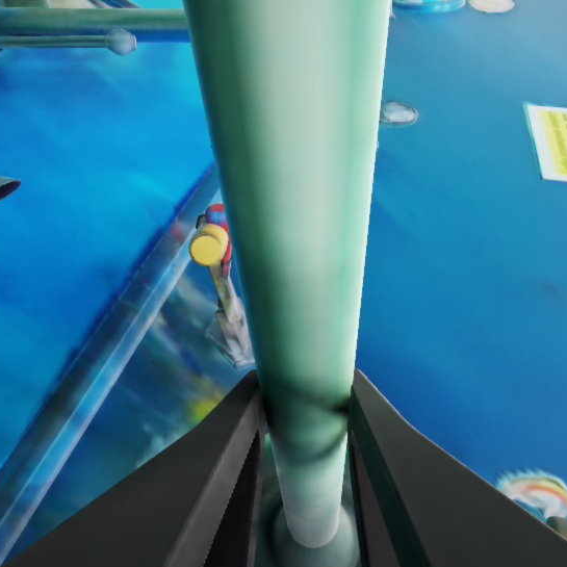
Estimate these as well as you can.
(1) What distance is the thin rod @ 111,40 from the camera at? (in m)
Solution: 0.459
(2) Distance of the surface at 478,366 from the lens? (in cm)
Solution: 28.2
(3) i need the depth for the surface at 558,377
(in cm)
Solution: 27.4
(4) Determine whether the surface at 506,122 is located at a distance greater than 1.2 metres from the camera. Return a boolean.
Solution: false
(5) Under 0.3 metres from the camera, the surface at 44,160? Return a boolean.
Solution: false
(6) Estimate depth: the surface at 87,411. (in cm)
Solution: 26.9
